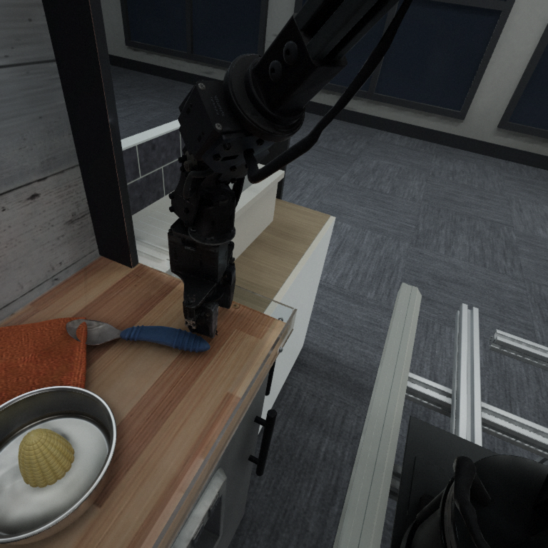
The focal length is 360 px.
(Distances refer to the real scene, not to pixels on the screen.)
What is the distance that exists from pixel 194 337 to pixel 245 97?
225 millimetres

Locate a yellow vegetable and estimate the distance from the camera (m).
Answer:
[35, 454], 0.224 m

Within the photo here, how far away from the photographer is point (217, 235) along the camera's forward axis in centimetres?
28.5

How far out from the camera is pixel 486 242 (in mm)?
1799

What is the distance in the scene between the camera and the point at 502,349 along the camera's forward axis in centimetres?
44.2

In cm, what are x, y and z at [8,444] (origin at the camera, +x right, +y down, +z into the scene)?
(-19.1, 12.3, 25.6)

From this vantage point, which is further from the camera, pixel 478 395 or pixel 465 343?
pixel 465 343

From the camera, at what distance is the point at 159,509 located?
238 mm

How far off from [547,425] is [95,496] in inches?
48.18

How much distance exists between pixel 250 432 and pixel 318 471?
48.5 centimetres

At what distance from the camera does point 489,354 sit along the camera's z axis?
47.40 inches

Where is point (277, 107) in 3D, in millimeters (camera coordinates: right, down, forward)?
(2, -85, 181)

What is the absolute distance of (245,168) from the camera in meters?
0.246

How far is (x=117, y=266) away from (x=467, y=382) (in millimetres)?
405

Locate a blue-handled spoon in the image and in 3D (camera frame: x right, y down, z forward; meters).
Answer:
[163,335], at (-0.102, 0.057, 0.330)

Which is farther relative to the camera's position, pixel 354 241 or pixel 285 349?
pixel 354 241

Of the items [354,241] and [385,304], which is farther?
[354,241]

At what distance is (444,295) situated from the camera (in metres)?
1.426

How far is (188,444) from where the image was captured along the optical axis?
0.273 metres
